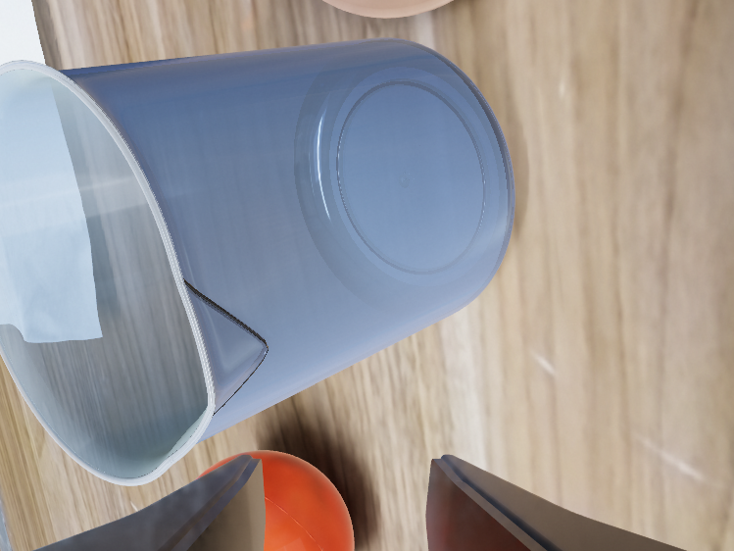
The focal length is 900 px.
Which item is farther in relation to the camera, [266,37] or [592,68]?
[266,37]

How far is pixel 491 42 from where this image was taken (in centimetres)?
19.6

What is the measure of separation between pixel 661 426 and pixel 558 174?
58 millimetres

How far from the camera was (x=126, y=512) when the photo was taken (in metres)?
0.39

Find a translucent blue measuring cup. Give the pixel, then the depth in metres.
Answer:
(311,221), 0.151 metres

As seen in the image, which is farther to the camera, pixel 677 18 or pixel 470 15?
pixel 470 15

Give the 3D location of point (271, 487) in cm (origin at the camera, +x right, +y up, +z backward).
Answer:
(-2.6, -5.8, -24.6)

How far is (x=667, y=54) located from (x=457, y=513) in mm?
117

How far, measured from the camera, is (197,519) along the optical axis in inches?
2.66

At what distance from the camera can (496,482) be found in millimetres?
84

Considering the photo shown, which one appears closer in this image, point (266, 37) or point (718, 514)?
point (718, 514)

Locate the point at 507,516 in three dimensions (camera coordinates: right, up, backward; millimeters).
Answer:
(11, -19, -70)

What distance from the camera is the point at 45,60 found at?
33.0 cm

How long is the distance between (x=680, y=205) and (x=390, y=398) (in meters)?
0.10

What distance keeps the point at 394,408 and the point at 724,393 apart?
9.4cm

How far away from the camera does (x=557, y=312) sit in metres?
0.20

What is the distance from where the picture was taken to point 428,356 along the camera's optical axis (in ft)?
0.77

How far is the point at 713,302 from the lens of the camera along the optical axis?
0.18 metres
